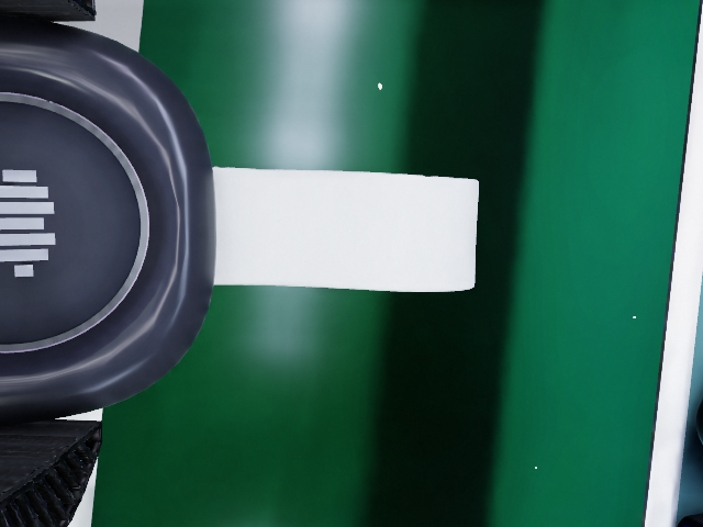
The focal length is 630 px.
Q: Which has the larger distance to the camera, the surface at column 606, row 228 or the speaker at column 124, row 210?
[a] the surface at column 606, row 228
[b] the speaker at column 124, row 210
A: [a] the surface at column 606, row 228
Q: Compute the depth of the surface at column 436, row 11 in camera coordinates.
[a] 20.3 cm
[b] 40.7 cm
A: [b] 40.7 cm
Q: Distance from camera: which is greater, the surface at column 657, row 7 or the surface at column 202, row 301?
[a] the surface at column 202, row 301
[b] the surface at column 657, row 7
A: [b] the surface at column 657, row 7
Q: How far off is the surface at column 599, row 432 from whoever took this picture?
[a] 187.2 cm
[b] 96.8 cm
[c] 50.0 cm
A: [c] 50.0 cm
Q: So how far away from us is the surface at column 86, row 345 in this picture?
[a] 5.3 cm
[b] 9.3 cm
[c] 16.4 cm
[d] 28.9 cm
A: [c] 16.4 cm
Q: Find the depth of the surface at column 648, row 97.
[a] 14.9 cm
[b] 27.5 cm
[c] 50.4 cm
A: [c] 50.4 cm
